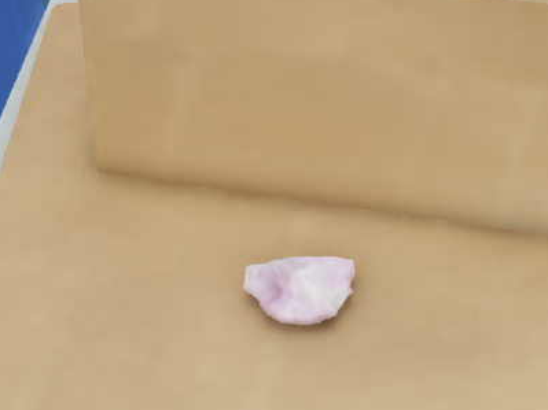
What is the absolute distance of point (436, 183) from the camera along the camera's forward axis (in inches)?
32.66

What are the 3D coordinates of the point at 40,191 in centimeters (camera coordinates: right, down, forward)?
(-7.2, -0.4, 86.3)

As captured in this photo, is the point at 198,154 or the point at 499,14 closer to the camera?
the point at 499,14

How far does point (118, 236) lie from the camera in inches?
33.05

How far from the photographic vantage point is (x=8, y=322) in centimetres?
80.4

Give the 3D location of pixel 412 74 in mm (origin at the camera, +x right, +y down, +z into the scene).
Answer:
(40, -38, 812)

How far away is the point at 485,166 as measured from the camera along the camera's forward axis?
82.1 cm

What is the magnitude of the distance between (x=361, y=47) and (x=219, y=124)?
0.186 feet

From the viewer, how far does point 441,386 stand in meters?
0.767

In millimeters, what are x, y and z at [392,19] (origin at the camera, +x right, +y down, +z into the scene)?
(34, -53, 804)

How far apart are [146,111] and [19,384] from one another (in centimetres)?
11.1

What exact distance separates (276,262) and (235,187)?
5.8 centimetres

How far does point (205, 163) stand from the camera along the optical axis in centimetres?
85.4

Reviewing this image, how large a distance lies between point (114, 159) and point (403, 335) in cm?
12.6

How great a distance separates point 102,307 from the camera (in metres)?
0.808

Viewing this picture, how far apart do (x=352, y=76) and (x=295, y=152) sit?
35mm

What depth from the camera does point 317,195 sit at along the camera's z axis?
2.777 ft

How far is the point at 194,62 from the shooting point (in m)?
0.835

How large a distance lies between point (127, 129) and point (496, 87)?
0.121 metres

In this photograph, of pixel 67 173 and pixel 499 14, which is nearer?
pixel 499 14
